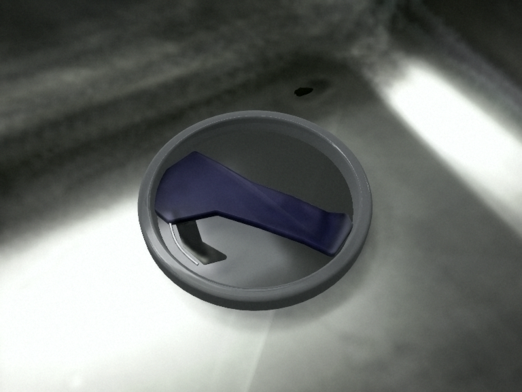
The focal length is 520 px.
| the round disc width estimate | 8.8 cm |
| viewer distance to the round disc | 19.7 cm |
